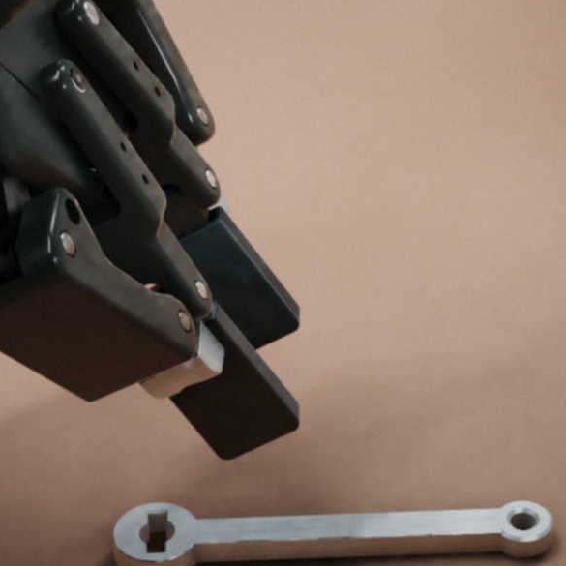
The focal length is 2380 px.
The connecting rod seen at (236, 539) to the spot at pixel (93, 549), how far (centimeters)? about 3.9cm
What depth does the camera see the connecting rod seen at (236, 539) at (centimeters)? about 60.0cm
If I'm looking through this camera, how far away is the spot at pixel (401, 463) (centimeters)? about 63.2cm
Estimate the camera's range to the spot at pixel (242, 420). Use centimeters. about 54.7cm
